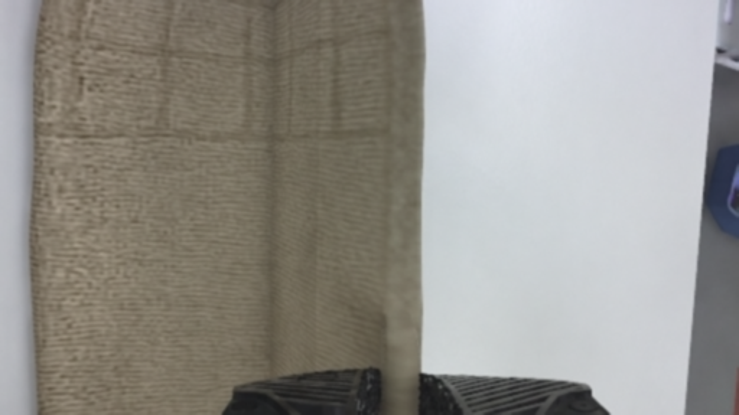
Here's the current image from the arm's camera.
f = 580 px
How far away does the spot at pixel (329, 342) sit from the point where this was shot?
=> 19 cm
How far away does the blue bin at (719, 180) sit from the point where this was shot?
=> 166 cm
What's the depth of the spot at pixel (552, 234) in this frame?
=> 32 cm
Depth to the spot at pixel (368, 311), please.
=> 17 cm
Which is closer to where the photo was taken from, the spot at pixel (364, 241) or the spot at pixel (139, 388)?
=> The spot at pixel (364, 241)
